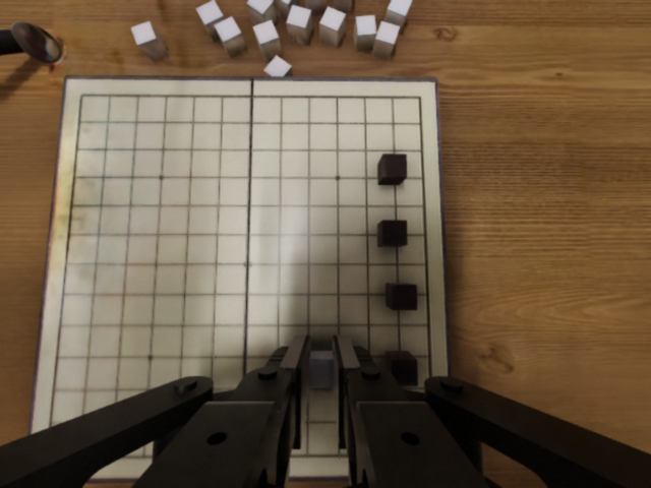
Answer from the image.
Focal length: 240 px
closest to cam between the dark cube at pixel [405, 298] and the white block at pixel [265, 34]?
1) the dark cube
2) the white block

1) the dark cube

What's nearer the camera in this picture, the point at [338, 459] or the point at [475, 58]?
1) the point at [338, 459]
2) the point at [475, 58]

1) the point at [338, 459]

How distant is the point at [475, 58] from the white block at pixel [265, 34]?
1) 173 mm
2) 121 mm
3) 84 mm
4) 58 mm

2) 121 mm

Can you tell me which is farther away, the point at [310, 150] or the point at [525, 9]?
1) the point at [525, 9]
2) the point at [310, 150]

1) the point at [525, 9]

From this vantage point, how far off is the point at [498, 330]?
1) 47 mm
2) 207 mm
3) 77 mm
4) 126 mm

4) 126 mm

